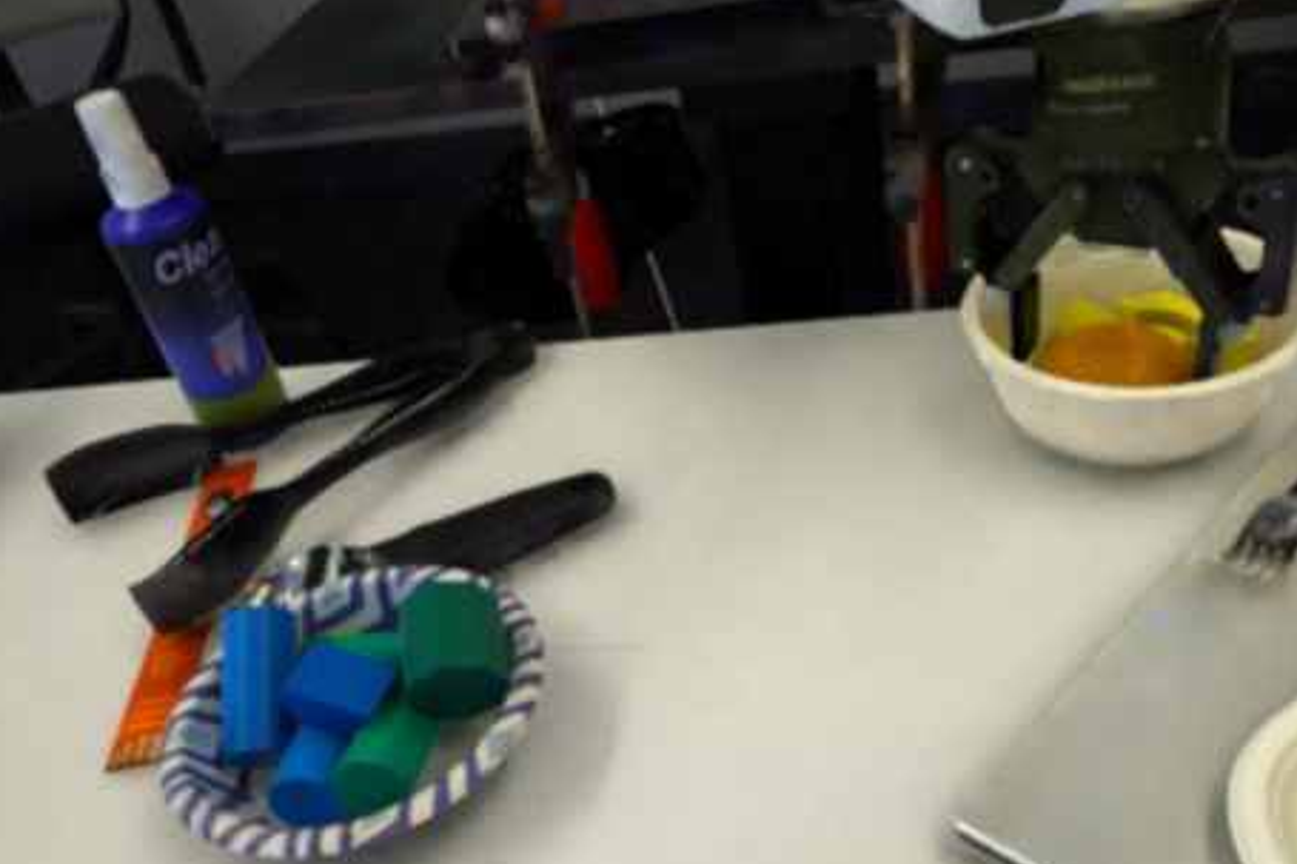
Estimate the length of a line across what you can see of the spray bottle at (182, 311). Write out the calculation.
Real size ~ 5.1 cm
Edge pixels: (148, 327), (239, 287)
Size in the image = sqrt((239 - 148)**2 + (327 - 287)**2) = 99 px
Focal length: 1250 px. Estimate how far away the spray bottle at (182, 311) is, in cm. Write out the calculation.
Distance = focal length * real size / size in the image = 1250 * 5.1 / 99 = 64.4 cm
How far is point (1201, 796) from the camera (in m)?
0.406
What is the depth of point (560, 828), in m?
0.464
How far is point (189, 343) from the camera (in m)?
0.652
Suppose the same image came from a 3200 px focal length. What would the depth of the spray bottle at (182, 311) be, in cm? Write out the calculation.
Distance = focal length * real size / size in the image = 3200 * 5.1 / 99 = 164.8 cm
